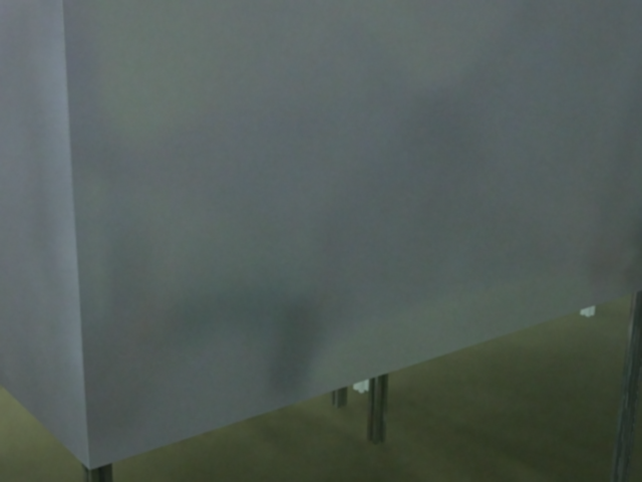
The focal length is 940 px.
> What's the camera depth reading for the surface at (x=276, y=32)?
1.21 m
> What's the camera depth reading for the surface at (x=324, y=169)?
1.31 m
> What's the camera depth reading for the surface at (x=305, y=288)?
1.34 m
